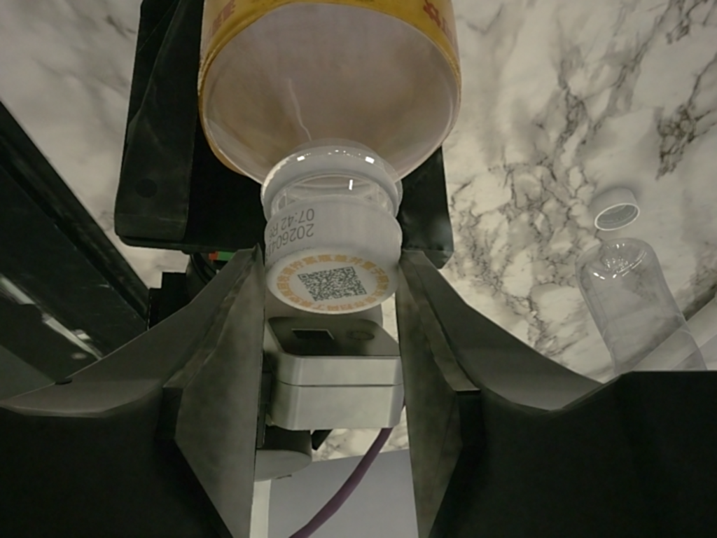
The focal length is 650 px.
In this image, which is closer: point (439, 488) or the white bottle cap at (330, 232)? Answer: The closer one is point (439, 488).
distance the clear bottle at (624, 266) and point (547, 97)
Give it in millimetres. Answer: It's about 180 mm.
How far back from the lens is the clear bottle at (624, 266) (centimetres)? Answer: 49 cm, roughly.
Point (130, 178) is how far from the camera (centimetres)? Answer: I'd estimate 20 cm.
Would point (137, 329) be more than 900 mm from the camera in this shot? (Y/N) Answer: N
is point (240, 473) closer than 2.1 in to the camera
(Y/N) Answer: N
